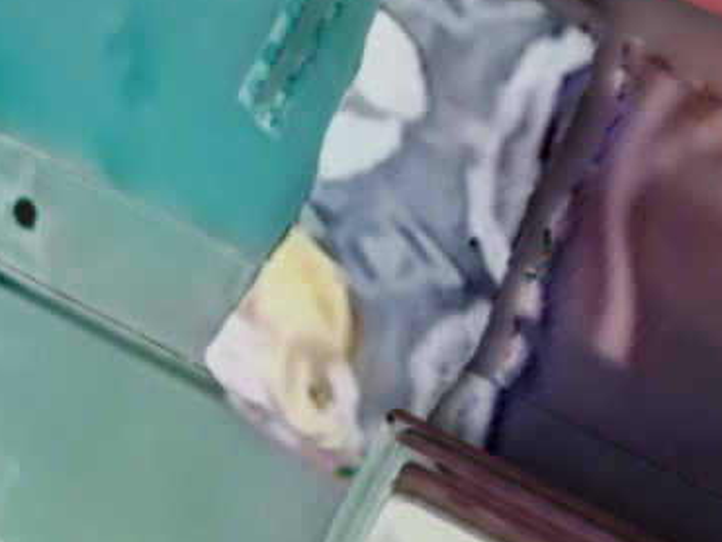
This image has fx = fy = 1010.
measured depth of pixel (529,61): 10 in
real distance pixel (452,196) to pixel (423,466): 3 in
Euclidean pixel (417,100)–pixel (537,83): 1 in
sensor-to-pixel (423,466) distance: 9 in
